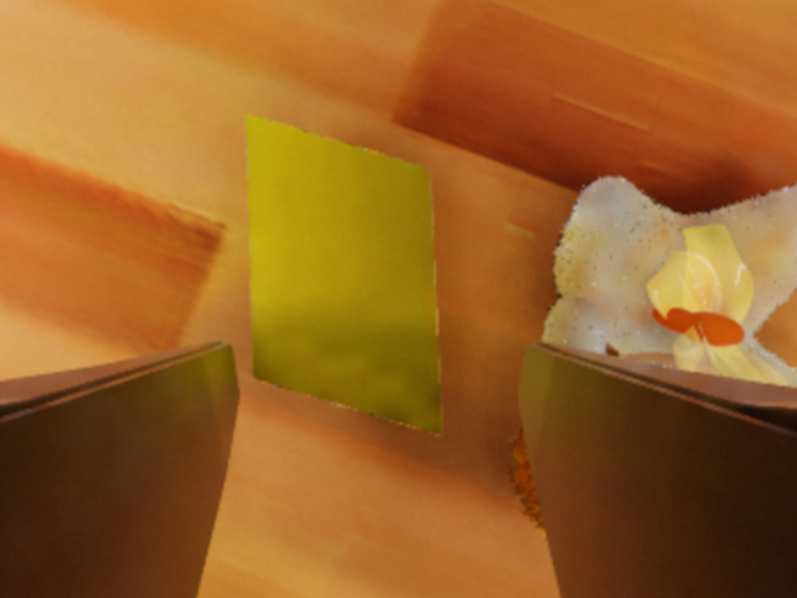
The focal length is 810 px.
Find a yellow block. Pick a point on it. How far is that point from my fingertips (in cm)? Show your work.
Where the fingertips would meet: at (378, 367), depth ≈ 11.8 cm
Yellow block: at (375, 222), depth ≈ 11.8 cm
Ahead = object depth − fingertip depth = 11.8 − 11.8 = 0.0 cm
Right of the fingertips ≈ 0.0 cm
Down from the fingertips ≈ -2.1 cm
Distance = √(ahead² + right² + down²) = √(0.0² + 0.0² + (-2.1)²) = 2.1 cm
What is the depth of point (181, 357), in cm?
9.1
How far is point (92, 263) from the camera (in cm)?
15.7
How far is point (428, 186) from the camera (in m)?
0.119
